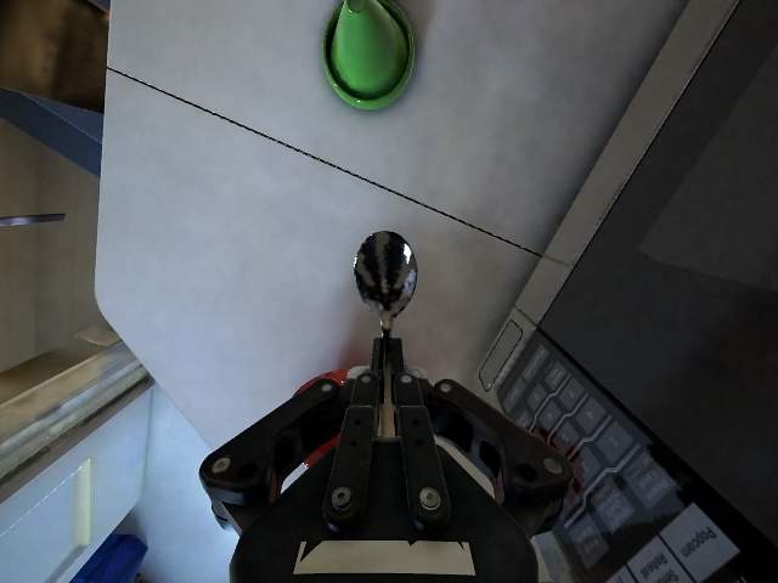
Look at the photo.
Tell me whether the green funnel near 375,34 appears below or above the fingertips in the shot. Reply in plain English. In the shot, the green funnel near 375,34 is above the fingertips.
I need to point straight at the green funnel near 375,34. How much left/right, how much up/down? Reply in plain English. The offset is 0.8 cm to the left and 18.7 cm up.
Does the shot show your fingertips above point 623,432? Yes.
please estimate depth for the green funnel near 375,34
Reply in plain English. Estimated at 17.2 cm.
